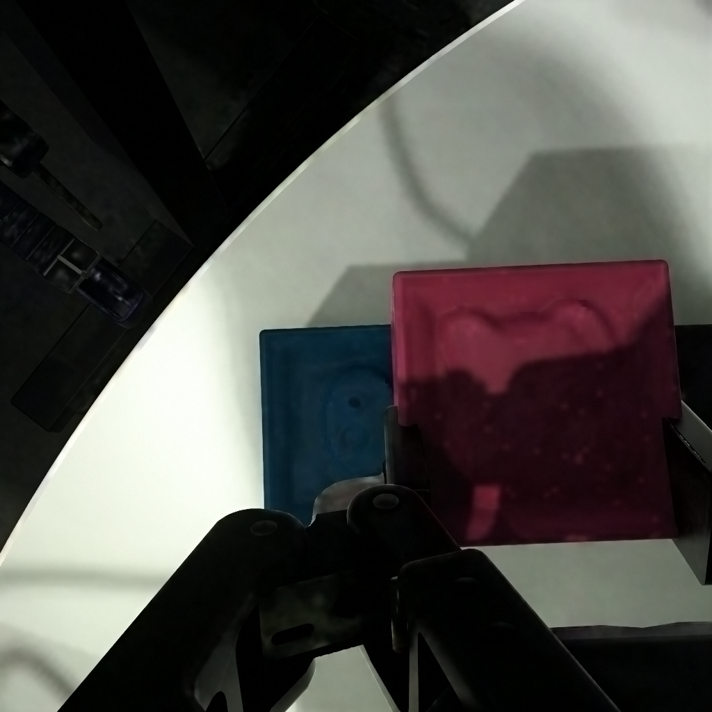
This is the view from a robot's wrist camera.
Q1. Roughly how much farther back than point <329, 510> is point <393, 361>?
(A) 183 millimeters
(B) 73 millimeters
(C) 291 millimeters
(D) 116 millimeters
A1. (B) 73 millimeters

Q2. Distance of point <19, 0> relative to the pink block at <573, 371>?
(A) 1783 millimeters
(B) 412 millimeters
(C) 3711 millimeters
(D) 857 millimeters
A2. (B) 412 millimeters

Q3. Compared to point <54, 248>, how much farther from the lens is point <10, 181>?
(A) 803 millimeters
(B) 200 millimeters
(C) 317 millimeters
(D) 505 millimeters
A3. (A) 803 millimeters

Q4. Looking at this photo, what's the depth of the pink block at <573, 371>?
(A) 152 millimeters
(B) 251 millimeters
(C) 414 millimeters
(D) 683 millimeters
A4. (A) 152 millimeters

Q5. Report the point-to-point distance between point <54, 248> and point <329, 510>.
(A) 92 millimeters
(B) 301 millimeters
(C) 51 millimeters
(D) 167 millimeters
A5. (D) 167 millimeters

